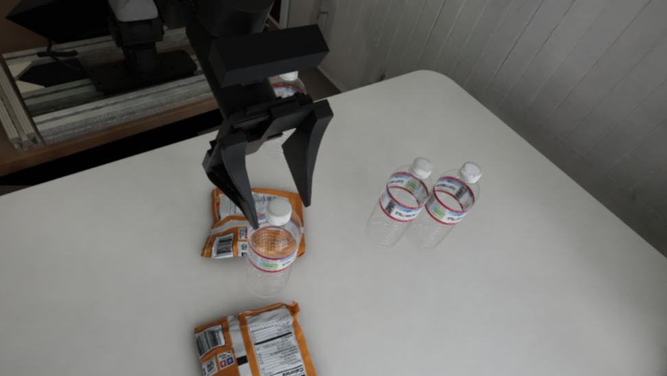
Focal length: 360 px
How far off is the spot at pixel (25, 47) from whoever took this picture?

approximately 795 mm

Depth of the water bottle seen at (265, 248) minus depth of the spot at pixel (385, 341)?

approximately -120 mm

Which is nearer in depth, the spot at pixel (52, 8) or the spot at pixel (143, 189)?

the spot at pixel (143, 189)

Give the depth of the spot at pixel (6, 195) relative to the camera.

approximately 547 mm

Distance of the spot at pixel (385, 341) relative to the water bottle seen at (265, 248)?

approximately 248 mm

